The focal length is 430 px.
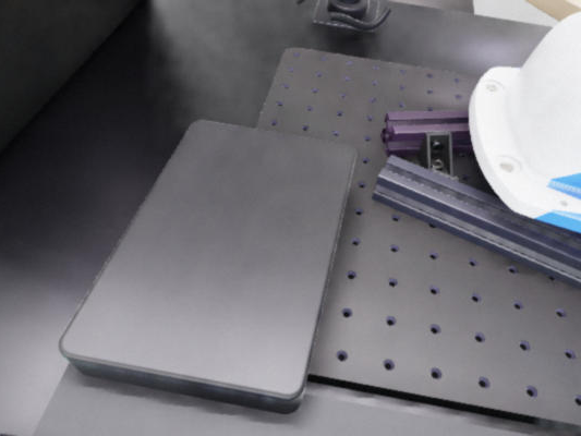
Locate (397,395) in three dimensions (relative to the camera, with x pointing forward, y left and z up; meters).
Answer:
(0.222, -0.056, -0.093)

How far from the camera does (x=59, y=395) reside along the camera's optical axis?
20.0 centimetres

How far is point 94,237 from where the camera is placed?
284 millimetres

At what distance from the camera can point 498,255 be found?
271 mm

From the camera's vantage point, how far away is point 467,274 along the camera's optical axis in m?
0.262

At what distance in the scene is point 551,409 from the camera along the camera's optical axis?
0.701ft

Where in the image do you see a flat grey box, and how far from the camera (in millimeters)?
[244,254], 221 millimeters

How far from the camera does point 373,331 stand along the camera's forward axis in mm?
236

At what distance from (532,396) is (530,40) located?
0.410 metres

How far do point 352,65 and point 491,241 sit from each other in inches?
8.50

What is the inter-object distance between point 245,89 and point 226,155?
145 mm

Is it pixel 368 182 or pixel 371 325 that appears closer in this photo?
pixel 371 325

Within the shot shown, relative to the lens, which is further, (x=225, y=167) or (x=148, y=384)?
(x=225, y=167)

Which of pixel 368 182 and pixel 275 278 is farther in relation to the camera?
pixel 368 182

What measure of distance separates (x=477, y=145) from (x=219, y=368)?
199 mm

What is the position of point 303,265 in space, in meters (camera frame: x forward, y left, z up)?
(0.219, -0.007, -0.024)

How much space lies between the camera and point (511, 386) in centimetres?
22.0

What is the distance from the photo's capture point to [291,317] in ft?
0.658
